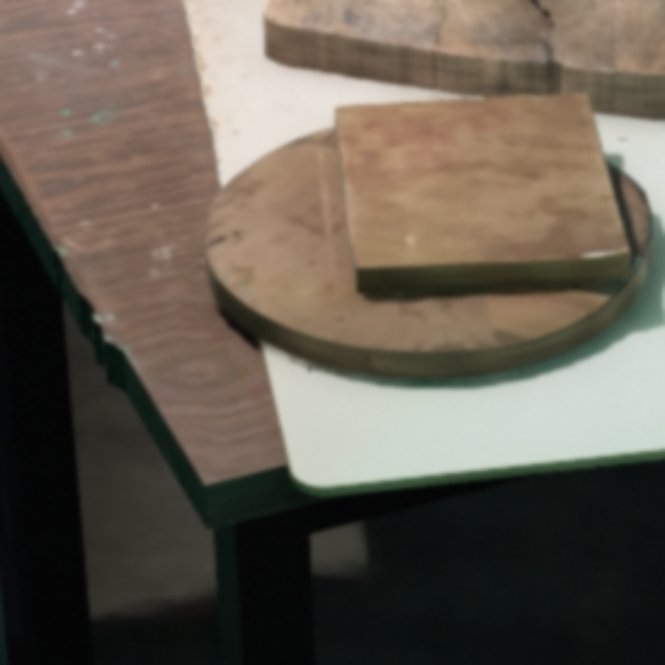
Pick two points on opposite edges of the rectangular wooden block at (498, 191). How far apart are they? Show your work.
Actual span ≈ 15.8 cm
Opposite edges: (344, 200), (611, 186)
Apparent span = √((611 − 344)² + (200 − 186)²) = 267 px
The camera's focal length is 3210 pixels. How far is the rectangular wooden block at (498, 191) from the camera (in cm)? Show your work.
Distance from the camera = focal length × actual span / apparent span = 3210 × 15.8 / 267 = 190.0 cm
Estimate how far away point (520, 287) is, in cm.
184.2
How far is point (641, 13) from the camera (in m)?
2.092
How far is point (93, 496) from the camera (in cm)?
288.3
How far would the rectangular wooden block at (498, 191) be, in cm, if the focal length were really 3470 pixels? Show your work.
Distance from the camera = focal length × actual span / apparent span = 3470 × 15.8 / 267 = 205.3 cm
